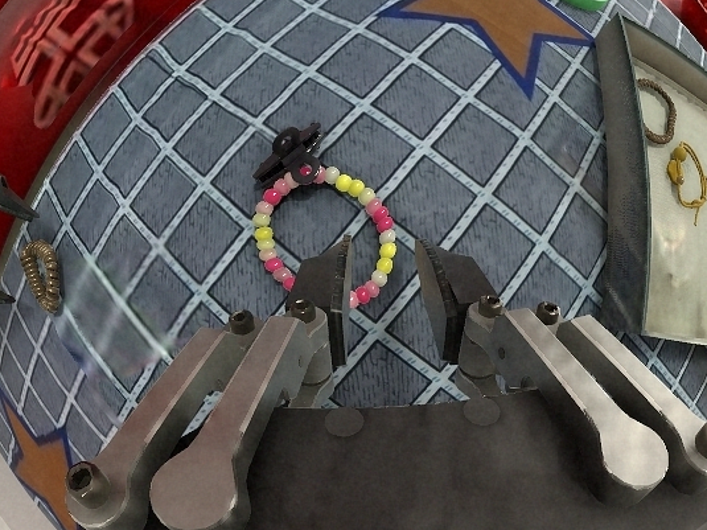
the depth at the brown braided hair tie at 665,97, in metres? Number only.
0.145

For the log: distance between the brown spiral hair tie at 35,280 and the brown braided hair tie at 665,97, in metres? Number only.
0.467

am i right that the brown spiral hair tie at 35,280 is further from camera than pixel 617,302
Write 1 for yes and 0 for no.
1

